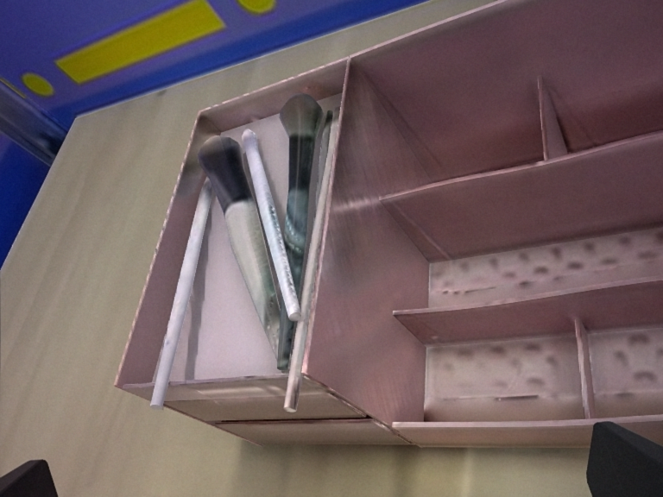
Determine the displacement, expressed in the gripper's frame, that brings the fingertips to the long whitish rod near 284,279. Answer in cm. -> left 1.3 centimeters, down 2.2 centimeters and forward 12.5 centimeters
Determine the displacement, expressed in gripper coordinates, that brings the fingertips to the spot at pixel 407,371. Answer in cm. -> right 4.4 centimeters, down 8.8 centimeters and forward 15.5 centimeters
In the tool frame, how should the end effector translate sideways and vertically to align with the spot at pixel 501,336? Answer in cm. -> right 9.1 centimeters and down 7.3 centimeters
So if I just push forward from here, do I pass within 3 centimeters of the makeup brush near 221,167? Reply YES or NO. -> NO
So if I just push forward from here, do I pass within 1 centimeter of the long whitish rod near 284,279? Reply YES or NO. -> NO
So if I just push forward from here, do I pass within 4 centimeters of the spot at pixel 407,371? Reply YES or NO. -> NO
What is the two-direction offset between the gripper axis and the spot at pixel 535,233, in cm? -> right 11.3 centimeters and down 2.9 centimeters
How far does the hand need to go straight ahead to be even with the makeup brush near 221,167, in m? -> 0.208 meters
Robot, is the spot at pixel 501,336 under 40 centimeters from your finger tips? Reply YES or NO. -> YES
